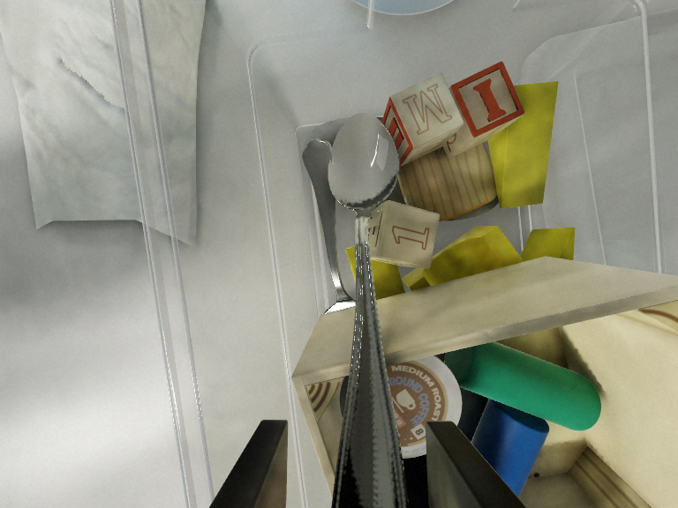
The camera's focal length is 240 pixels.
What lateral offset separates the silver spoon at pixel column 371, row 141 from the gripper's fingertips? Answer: Right by 16 mm
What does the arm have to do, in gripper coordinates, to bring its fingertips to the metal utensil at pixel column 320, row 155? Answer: Left by 17 mm, up by 129 mm, forward by 70 mm
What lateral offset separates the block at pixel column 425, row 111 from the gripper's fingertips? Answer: Right by 40 mm
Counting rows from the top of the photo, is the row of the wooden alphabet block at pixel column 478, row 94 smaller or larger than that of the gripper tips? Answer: Smaller
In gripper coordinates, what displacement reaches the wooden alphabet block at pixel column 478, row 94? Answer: Right by 68 mm, up by 145 mm, forward by 39 mm
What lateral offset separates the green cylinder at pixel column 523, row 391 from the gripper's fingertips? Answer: Right by 79 mm
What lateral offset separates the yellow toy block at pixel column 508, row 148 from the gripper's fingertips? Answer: Right by 96 mm
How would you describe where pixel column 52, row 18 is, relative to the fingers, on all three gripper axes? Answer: Left by 196 mm, up by 224 mm, forward by 63 mm
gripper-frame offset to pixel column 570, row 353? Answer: Right by 119 mm, up by 11 mm, forward by 62 mm
